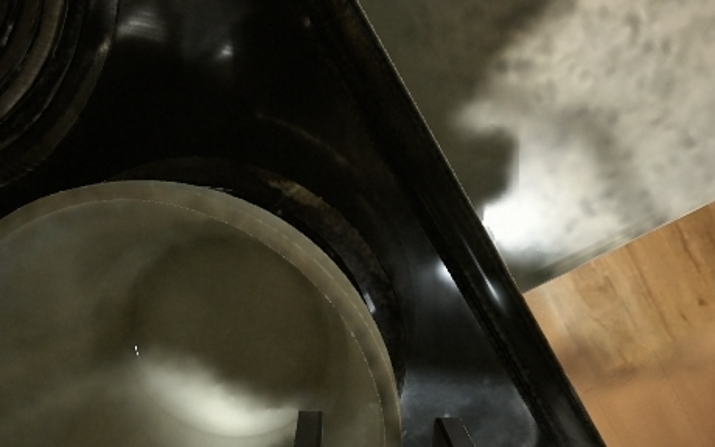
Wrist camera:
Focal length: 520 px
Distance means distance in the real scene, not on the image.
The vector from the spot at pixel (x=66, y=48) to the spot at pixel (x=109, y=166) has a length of 65 mm.
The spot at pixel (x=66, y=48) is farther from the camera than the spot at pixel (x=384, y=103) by 35 mm.
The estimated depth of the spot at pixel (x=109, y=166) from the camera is 240 mm.
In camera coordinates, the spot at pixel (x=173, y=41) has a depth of 227 mm.
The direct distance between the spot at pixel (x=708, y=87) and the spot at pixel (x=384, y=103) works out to 156 mm.
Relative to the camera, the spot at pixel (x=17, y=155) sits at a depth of 238 mm.
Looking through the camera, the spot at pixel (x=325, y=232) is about 234 mm away.
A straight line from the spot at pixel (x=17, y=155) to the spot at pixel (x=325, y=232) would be 149 mm long.
